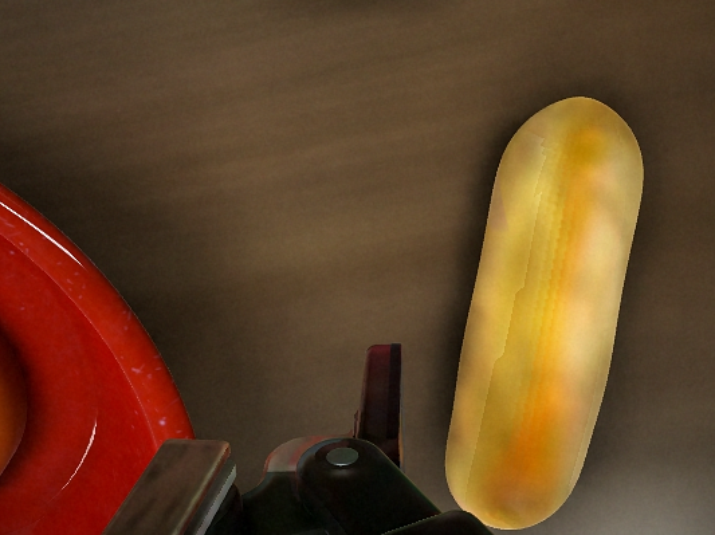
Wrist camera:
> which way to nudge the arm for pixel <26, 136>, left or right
Left
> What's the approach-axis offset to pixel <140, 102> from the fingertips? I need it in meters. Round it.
0.04 meters
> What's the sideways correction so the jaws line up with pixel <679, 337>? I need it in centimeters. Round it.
Right by 3 centimeters
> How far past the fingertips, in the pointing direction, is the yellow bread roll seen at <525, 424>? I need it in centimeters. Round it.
2 centimeters
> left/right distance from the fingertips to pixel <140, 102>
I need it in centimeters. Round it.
Left by 9 centimeters
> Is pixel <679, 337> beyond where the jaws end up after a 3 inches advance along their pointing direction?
Nope
